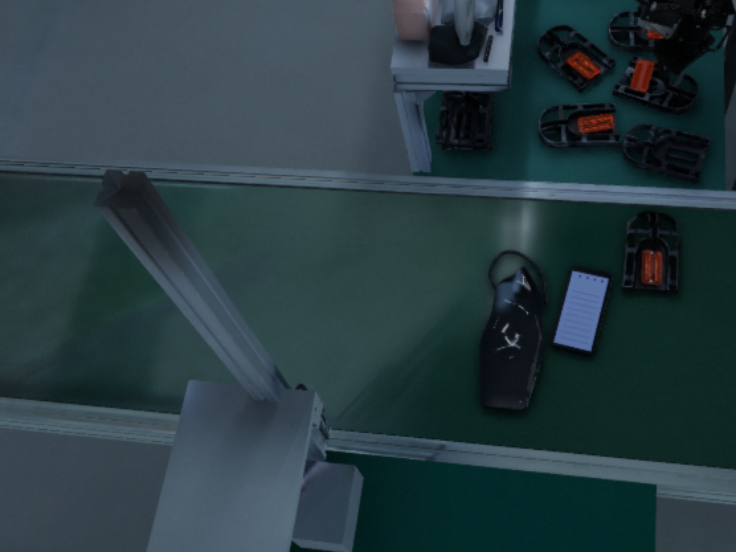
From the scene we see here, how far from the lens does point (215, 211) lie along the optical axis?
1.937 m

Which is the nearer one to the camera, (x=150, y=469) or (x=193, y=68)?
(x=150, y=469)

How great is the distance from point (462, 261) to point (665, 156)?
453 millimetres

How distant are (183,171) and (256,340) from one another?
2.817 ft

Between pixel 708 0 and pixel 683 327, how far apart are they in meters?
0.572

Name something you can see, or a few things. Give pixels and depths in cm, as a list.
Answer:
- phone [584,322]: 168.5 cm

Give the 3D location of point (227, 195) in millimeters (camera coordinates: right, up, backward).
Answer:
(-295, 169, -1950)

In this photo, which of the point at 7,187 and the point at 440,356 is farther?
the point at 7,187

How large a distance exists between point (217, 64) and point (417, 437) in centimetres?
196.9

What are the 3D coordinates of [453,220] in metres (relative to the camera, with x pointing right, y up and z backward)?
(0.170, 0.111, -1.837)

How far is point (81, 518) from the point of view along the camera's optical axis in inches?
101.78

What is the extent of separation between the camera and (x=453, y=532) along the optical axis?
1.566 meters

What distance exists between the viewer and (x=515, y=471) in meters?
1.594

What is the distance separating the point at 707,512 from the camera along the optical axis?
2325 millimetres

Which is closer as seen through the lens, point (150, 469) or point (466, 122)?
point (466, 122)

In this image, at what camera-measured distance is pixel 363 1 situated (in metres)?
3.247

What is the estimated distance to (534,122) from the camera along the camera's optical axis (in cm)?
189.7

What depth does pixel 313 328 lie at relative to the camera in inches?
70.17
